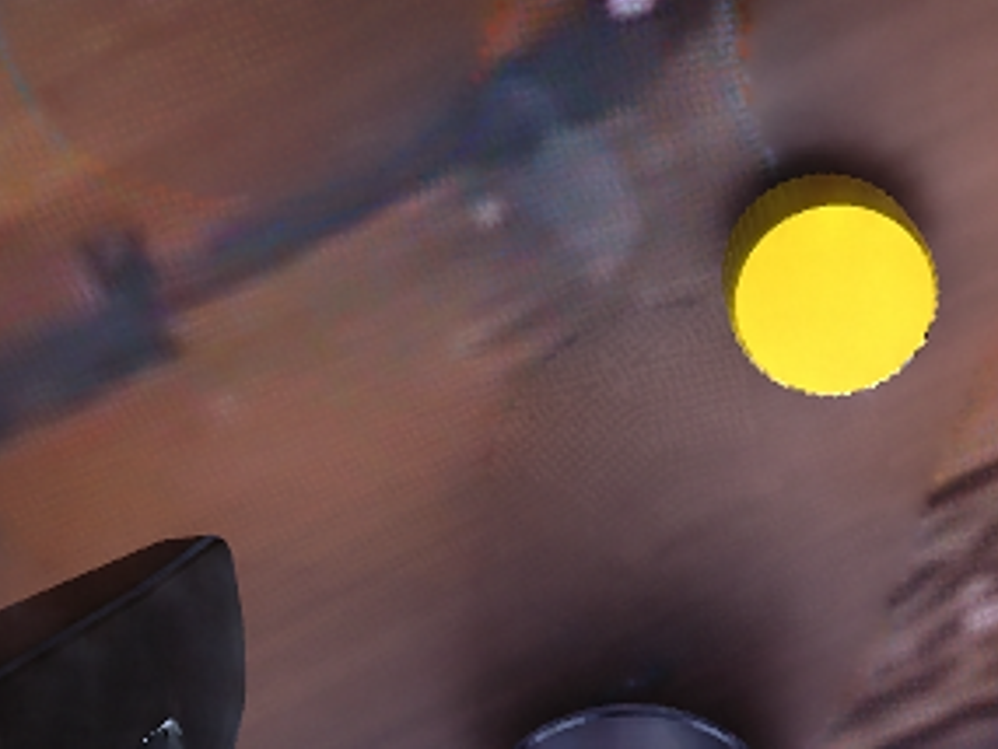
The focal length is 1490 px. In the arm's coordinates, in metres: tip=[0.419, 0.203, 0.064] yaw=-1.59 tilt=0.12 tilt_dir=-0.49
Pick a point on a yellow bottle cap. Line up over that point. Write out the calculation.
Yellow bottle cap: pixel (814, 278)
Going straight down, the gripper lands at: (625, 186)
Offset right in the picture: about 0.027 m
Offset up in the picture: about -0.010 m
Picture right, in the arm's axes = (cos(yaw), sin(yaw)) = (cos(-1.59), sin(-1.59)) = (-0.019, -1.000)
Picture up, in the arm's axes = (-sin(yaw), cos(yaw)) = (1.000, -0.019)
Move = offset right * picture right + offset up * picture up = 0.027 * (-0.019, -1.000) + (-0.010) * (1.000, -0.019) = (-0.011, -0.027) m
New position = tip + move = (0.419, 0.203) + (-0.011, -0.027) = (0.408, 0.176) m
Distance to move = sqrt((-0.011)^2 + (-0.027)^2) = 0.029 m
Lined up to begin with (within 0.02 m)? 0.029 >= 0.02, so no
